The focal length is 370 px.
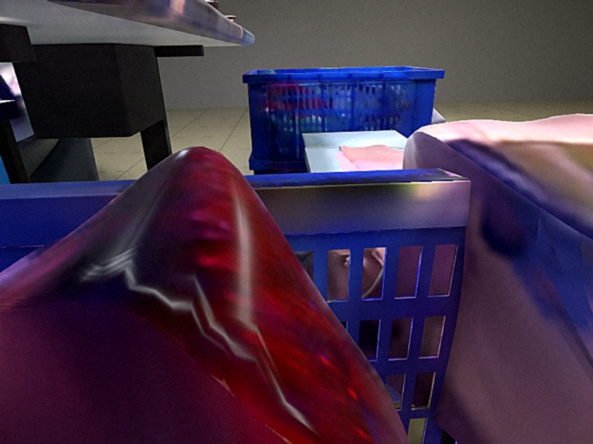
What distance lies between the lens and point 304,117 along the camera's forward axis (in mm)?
1304

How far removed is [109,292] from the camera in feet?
0.221

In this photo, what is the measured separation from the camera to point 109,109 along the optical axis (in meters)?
0.832

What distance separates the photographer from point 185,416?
0.222 feet

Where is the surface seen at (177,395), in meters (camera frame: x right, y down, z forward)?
(-0.021, 0.031, 0.066)

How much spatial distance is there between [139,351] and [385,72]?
131.8 cm

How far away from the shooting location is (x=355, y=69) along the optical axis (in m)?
1.605

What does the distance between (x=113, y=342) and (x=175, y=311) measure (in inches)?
0.54

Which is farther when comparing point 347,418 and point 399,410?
point 399,410

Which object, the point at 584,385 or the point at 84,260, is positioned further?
the point at 584,385

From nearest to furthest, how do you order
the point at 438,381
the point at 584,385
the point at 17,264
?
the point at 17,264 < the point at 584,385 < the point at 438,381

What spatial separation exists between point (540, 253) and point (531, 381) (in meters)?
0.072

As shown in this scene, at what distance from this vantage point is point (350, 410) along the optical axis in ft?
0.231

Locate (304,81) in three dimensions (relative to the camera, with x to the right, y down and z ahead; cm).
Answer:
(2.7, -46.6, 123.9)

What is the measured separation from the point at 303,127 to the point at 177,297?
4.257ft

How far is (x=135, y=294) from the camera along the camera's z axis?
0.067m

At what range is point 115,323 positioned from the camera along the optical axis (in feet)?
0.215
